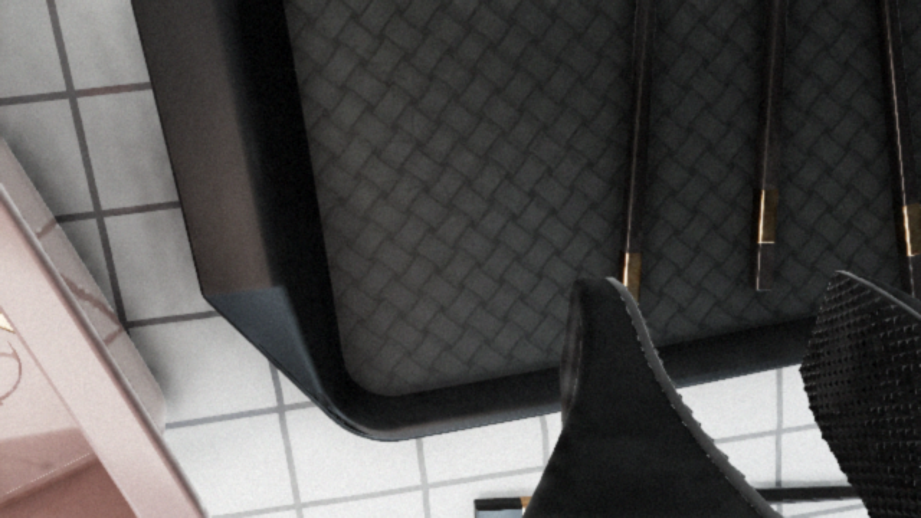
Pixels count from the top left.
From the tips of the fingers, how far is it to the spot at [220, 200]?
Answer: Approximately 154 millimeters.
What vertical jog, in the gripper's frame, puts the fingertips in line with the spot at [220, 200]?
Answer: You'd move 28 millimeters down.
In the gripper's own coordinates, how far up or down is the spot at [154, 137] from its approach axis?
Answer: Move the gripper 20 millimeters down.
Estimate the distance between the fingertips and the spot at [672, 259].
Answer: Roughly 155 millimeters.
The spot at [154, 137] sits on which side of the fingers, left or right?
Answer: The answer is left.
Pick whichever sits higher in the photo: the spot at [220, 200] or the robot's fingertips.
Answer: The spot at [220, 200] is higher in the photo.
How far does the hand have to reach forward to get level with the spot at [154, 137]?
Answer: 136 millimeters or so.
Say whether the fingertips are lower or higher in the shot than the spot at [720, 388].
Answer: In the shot, the fingertips appear higher than the spot at [720, 388].
